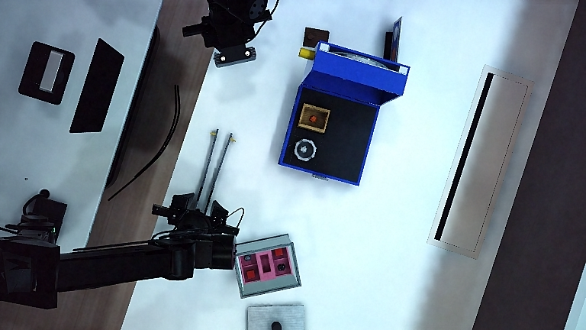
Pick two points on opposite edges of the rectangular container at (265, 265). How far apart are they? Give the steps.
Physical size ≈ 11.6 cm
Edges: (235, 271), (296, 259)
Size in the image = √((296 - 235)² + (271 - 259)²) = 62 px
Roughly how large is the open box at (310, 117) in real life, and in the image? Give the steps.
Physical size ≈ 5.6 cm
Edges: (299, 114), (327, 122)
Size in the image = √((327 - 299)² + (122 - 114)²) = 29 px
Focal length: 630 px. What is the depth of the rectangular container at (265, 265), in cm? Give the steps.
Distance from the camera = focal length × physical size / size in the image = 630 × 11.6 / 62 = 117.9 cm
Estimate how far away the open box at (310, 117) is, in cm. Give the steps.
Distance from the camera = focal length × physical size / size in the image = 630 × 5.6 / 29 = 121.7 cm
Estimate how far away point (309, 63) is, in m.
1.20
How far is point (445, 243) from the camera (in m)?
1.35
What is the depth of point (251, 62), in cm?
131.0
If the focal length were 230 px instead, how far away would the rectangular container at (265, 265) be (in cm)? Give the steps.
Distance from the camera = focal length × physical size / size in the image = 230 × 11.6 / 62 = 43.0 cm
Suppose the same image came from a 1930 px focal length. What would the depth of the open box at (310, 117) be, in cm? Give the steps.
Distance from the camera = focal length × physical size / size in the image = 1930 × 5.6 / 29 = 372.7 cm
